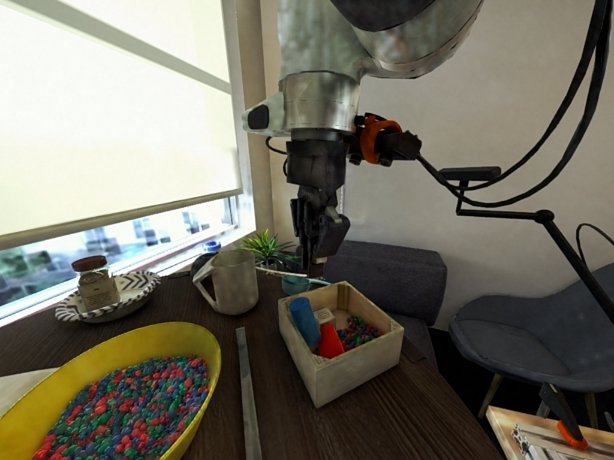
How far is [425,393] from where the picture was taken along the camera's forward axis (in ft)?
0.835

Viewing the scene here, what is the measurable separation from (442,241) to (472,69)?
36.94 inches

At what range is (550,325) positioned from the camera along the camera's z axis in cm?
118.4

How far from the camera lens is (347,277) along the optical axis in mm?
1361

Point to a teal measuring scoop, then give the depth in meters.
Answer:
(301, 284), 0.414 meters

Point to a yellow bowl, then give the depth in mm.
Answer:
(81, 371), 230 mm

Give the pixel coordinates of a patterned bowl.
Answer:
(127, 290)

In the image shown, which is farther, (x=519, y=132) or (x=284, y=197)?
(x=284, y=197)

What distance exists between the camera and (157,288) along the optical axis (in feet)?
1.565

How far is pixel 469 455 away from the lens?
0.200m

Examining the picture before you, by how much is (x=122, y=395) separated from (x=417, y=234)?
4.911 ft

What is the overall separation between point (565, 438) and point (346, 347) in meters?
0.470

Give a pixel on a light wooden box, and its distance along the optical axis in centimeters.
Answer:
(344, 368), 24.0 centimeters

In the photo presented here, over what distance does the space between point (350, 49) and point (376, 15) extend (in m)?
0.086

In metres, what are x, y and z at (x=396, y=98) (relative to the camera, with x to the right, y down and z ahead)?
(0.520, -0.763, 1.206)

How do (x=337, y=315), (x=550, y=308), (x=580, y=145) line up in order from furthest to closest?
(x=550, y=308) → (x=580, y=145) → (x=337, y=315)

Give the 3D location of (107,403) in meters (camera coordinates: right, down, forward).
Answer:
(-0.214, 0.187, 0.223)

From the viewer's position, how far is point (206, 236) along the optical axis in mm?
1305

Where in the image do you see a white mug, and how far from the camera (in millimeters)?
[235,279], 362 millimeters

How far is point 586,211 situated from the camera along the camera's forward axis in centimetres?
107.3

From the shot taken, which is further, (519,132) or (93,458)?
(519,132)

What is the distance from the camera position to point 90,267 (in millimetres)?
357
